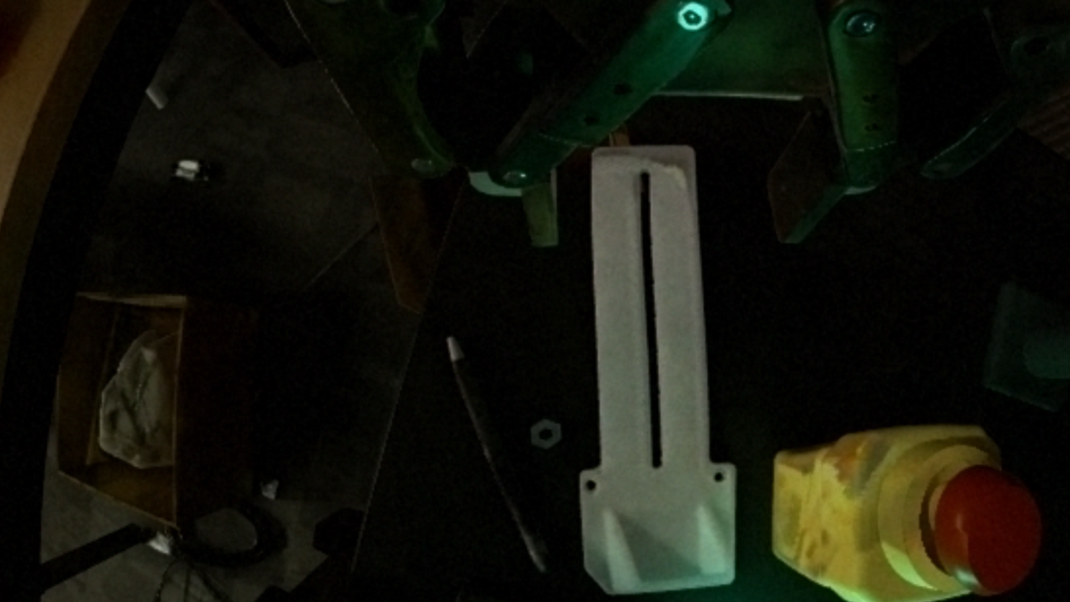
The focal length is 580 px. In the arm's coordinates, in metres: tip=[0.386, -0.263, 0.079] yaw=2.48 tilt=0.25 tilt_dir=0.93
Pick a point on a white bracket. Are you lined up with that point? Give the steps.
White bracket: at (624, 553)
Going straight down, the gripper lands at: (642, 246)
Gap right in the picture ≈ -0.011 m
Gap up in the picture ≈ -0.116 m
Picture right, in the arm's axes = (cos(yaw), sin(yaw)) = (cos(2.48), sin(2.48)) = (-0.789, 0.614)
Picture up, in the arm's axes = (-sin(yaw), cos(yaw)) = (-0.614, -0.789)
Move = gap right × picture right + gap up × picture up = -0.011 × (-0.789, 0.614) + (-0.116) × (-0.614, -0.789) = (0.080, 0.085) m
Target = tip + move = (0.386, -0.263) + (0.080, 0.085) = (0.466, -0.178) m
Distance to move = √(0.080² + 0.085²) = 0.117 m
Lined up (within 0.02 m)? 0.117 ≥ 0.02, so no
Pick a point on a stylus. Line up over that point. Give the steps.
Stylus: at (500, 473)
Going straight down, the gripper lands at: (642, 246)
Gap right in the picture ≈ -0.054 m
Gap up in the picture ≈ -0.082 m
Picture right, in the arm's axes = (cos(yaw), sin(yaw)) = (cos(2.48), sin(2.48)) = (-0.789, 0.614)
Picture up, in the arm's axes = (-sin(yaw), cos(yaw)) = (-0.614, -0.789)
Move = gap right × picture right + gap up × picture up = -0.054 × (-0.789, 0.614) + (-0.082) × (-0.614, -0.789) = (0.093, 0.032) m
Target = tip + move = (0.386, -0.263) + (0.093, 0.032) = (0.479, -0.231) m
Distance to move = √(0.093² + 0.032²) = 0.098 m
Lined up already (within 0.02 m)? 0.098 ≥ 0.02, so no
